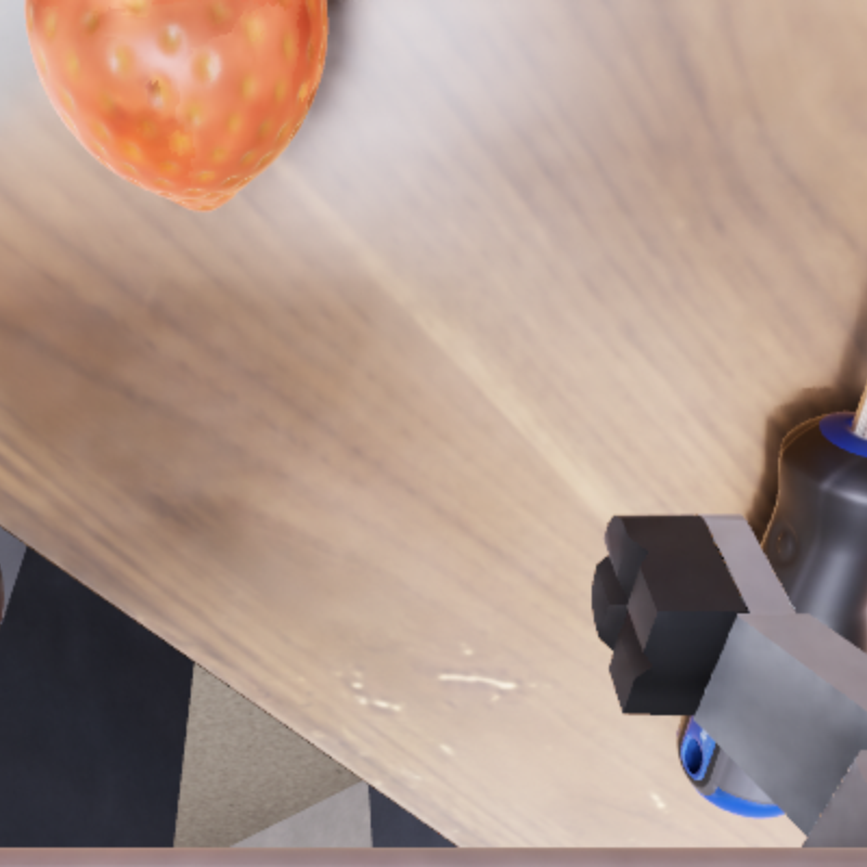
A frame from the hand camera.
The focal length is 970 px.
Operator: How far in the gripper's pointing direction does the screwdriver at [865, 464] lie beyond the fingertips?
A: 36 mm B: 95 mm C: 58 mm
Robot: C: 58 mm
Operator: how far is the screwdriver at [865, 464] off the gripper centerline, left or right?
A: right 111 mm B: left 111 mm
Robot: A: right 111 mm
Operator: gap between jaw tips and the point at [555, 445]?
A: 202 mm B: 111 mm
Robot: B: 111 mm
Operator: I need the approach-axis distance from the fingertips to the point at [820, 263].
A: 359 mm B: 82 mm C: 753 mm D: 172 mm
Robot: B: 82 mm
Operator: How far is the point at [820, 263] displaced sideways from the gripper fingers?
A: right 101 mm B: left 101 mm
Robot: A: right 101 mm
